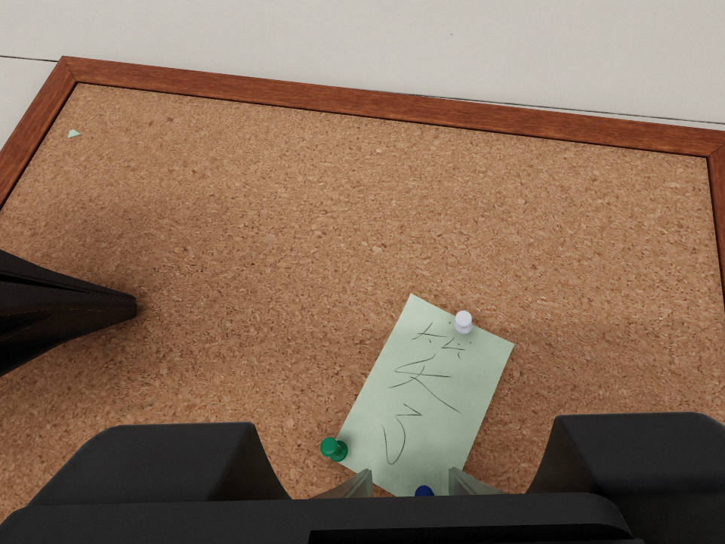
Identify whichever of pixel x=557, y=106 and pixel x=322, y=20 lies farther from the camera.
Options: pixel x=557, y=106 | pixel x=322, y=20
pixel x=322, y=20
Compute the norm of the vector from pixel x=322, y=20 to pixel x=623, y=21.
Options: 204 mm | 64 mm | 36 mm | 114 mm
204 mm
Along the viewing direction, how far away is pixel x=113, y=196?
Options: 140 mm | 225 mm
225 mm
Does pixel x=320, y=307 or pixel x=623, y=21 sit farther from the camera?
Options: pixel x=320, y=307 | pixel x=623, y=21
pixel x=623, y=21
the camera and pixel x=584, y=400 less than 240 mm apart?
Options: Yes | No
Yes
